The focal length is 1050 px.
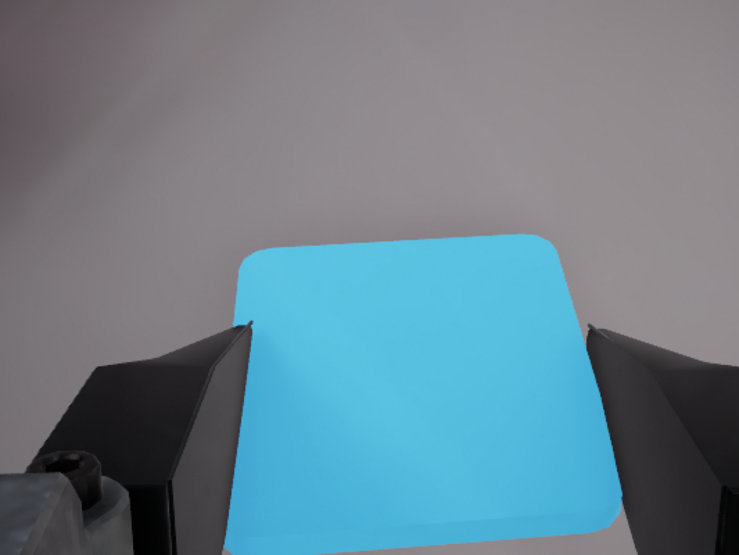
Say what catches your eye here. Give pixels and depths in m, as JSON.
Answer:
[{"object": "blue rectangular block", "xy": [408, 437], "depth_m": 0.126}]

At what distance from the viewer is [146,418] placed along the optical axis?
95 millimetres

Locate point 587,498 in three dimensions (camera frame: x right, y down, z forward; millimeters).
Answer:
(25, 25, 119)

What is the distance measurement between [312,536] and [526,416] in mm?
31

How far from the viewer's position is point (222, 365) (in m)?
0.11

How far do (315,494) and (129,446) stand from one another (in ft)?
0.11

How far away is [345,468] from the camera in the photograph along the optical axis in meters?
0.12

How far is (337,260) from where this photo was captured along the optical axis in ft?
0.51

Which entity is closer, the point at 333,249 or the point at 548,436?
the point at 548,436

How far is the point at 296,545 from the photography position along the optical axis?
0.380 ft

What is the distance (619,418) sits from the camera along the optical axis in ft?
0.40

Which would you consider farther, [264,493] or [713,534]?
[264,493]

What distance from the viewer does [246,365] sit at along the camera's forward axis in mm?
134

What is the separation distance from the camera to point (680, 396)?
3.96 inches

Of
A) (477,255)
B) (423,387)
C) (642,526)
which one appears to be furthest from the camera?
(477,255)

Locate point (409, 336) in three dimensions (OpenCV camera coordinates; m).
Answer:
(0.005, 0.008, 0.142)

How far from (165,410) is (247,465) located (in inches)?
1.09
